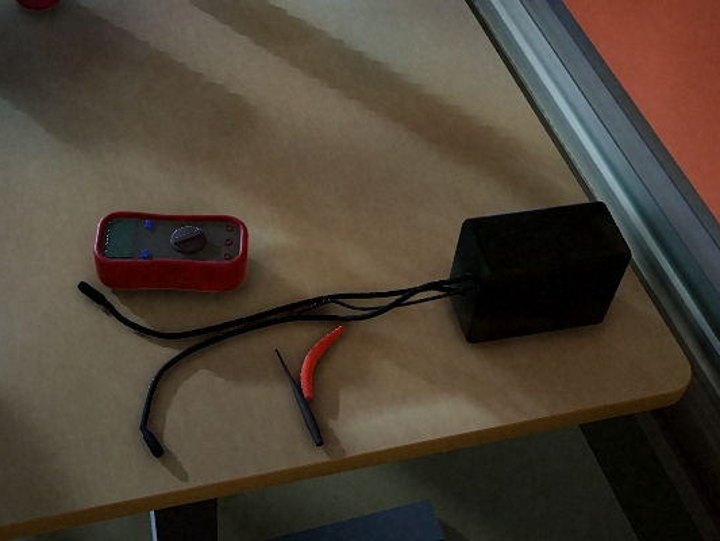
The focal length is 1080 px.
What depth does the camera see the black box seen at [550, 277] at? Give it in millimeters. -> 964 mm.
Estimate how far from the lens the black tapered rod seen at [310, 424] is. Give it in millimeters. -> 935 mm.
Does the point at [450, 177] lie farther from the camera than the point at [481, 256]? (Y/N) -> Y.
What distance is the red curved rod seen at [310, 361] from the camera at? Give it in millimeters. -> 976 mm.
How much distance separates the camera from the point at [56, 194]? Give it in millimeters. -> 1092 mm.
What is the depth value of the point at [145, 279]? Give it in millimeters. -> 1004 mm.
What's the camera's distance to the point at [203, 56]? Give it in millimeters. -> 1252 mm.
